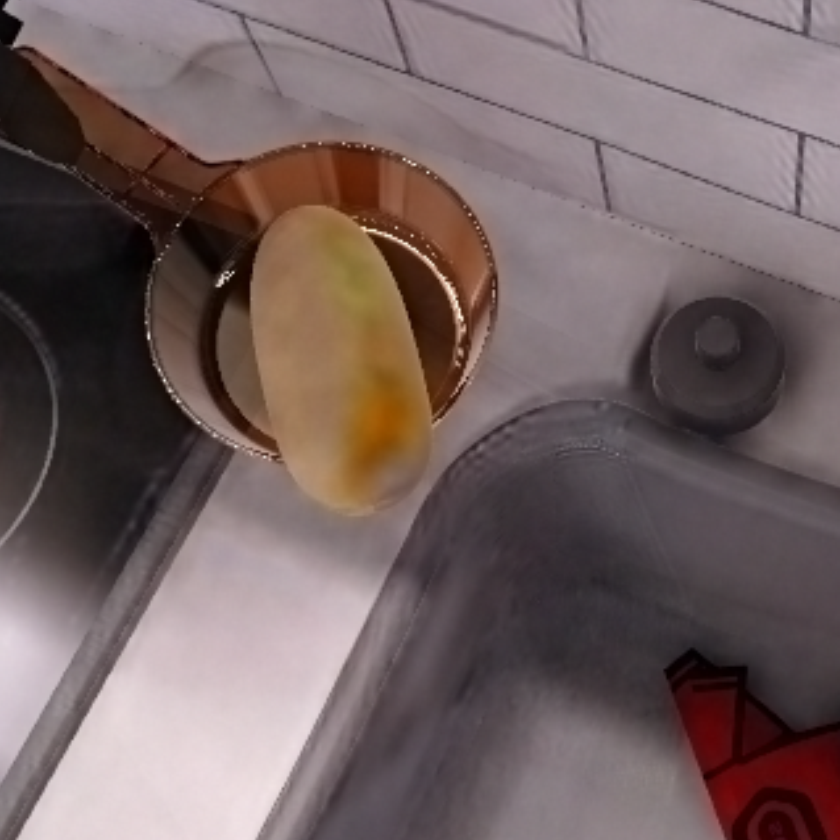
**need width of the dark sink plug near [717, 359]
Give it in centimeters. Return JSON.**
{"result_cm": 3.2}

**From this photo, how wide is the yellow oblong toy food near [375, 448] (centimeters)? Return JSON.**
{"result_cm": 3.5}

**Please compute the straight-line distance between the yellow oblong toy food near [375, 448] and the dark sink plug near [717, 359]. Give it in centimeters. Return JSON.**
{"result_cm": 8.4}

